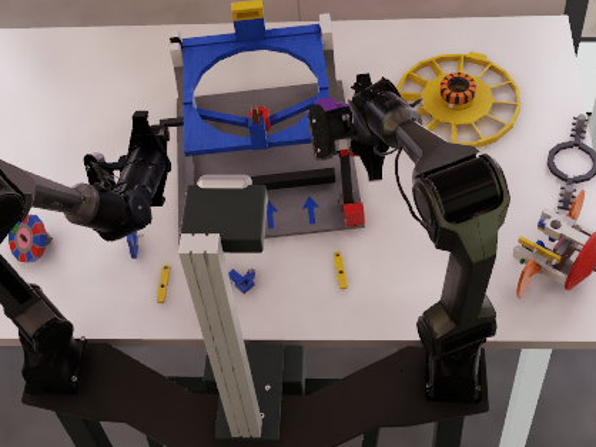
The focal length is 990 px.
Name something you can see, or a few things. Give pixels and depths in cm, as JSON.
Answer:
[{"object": "guide wheel", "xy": [447, 107], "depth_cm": 178.1}]

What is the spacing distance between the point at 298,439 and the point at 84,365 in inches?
13.97

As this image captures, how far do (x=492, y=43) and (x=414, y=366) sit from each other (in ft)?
2.349

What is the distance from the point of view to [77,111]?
6.104 feet

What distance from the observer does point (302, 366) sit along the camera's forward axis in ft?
4.964

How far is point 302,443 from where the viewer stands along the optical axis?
143.0 cm

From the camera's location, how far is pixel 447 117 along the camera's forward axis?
177.0cm

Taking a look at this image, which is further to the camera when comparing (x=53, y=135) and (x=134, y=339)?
(x=53, y=135)

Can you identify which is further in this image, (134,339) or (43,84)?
(43,84)

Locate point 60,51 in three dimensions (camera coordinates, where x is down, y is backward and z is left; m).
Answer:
(-0.342, -1.960, 0.472)

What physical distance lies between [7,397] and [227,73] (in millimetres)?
1009

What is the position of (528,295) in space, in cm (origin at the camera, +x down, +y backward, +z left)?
(11.3, -156.2, -36.1)

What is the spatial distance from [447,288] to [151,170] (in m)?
0.481

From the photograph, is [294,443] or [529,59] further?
[529,59]

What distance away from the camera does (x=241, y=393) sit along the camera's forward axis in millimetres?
1324

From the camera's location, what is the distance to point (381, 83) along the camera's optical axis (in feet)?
4.386

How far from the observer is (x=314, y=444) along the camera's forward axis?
1428 millimetres

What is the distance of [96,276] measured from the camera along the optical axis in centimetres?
163.7
